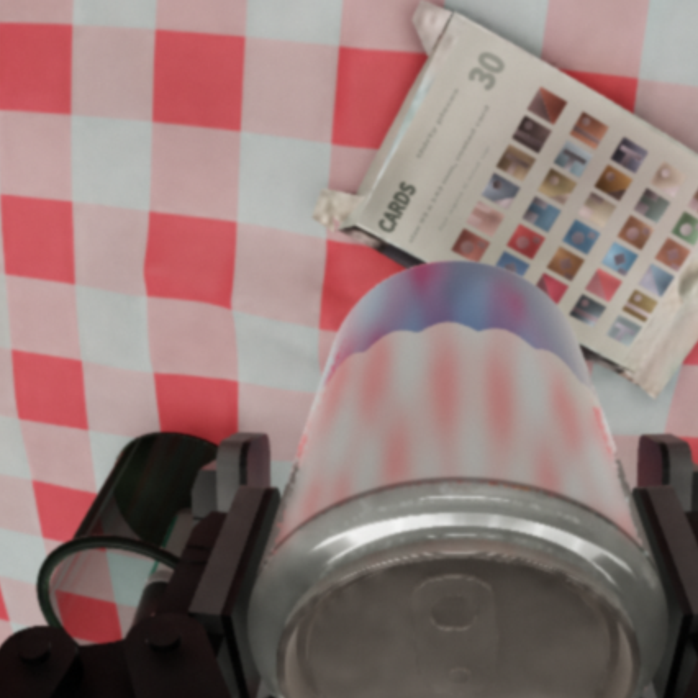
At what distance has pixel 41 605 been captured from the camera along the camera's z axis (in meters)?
0.322

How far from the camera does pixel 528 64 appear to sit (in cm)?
28.5

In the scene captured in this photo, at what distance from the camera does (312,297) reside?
1.118 feet

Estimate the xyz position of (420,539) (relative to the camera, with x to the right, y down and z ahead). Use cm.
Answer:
(0.9, 2.5, 10.3)

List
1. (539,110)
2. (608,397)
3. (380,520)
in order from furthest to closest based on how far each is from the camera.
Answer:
(608,397) > (539,110) > (380,520)

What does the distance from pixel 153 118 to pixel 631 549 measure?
0.928ft

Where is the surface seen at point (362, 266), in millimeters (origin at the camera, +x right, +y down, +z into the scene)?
(6, -35, 335)

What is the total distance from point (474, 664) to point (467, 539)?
0.081ft

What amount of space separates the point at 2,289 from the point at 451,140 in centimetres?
22.9

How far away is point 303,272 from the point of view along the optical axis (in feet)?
1.119

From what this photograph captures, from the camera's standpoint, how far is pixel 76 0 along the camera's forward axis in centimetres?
30.7

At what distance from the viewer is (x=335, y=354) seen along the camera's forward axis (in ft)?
0.573

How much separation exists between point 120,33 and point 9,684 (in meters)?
0.284

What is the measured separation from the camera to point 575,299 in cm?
32.1

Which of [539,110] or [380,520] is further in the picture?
[539,110]

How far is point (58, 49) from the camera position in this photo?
0.317 meters
